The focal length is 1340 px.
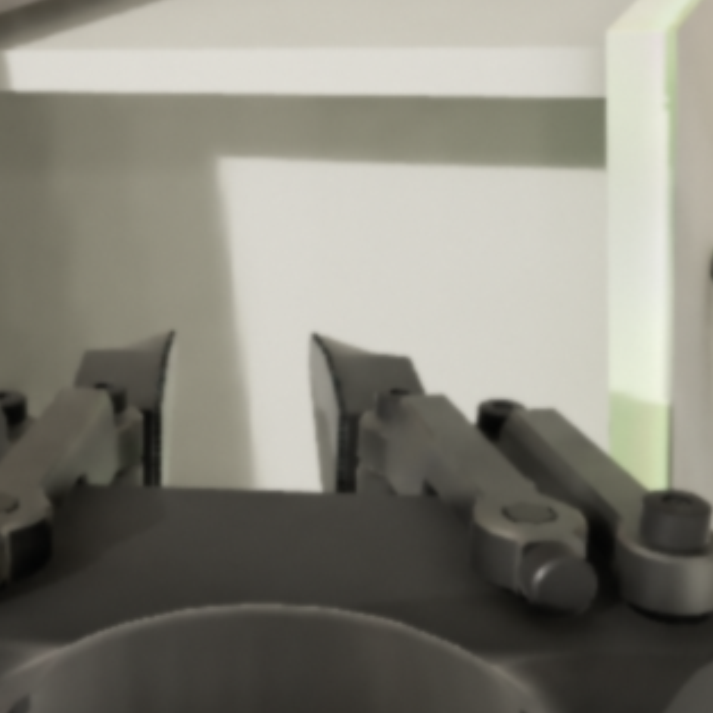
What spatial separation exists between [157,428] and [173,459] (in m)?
0.37

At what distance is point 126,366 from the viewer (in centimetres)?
19.6

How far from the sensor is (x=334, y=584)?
13.0 cm

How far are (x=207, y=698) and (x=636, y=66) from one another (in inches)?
9.17

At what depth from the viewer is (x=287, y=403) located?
0.51 metres

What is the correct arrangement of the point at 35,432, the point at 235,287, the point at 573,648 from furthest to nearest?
the point at 235,287 > the point at 35,432 > the point at 573,648

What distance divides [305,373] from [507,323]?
8.2 cm

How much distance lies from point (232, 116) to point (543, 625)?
1.194 ft

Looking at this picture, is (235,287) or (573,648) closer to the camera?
(573,648)

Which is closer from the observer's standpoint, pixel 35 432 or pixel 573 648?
pixel 573 648

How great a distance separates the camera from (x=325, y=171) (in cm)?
46.4

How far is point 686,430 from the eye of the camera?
348 millimetres

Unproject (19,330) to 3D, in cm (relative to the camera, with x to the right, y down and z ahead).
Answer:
(-13.9, -1.1, 54.4)

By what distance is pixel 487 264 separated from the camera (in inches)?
17.99

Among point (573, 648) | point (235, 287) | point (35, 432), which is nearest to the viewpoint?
point (573, 648)

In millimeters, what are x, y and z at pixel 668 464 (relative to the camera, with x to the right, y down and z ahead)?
(74, 26, 330)

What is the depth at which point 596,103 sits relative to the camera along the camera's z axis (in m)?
0.42

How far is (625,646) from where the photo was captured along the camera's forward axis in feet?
0.41

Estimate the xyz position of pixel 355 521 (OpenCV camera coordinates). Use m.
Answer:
(0.000, 0.018, 0.145)

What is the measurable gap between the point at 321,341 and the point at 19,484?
9.8cm

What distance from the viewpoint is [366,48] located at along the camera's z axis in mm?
335

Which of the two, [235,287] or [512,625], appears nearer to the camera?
[512,625]

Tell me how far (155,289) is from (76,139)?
0.07 m
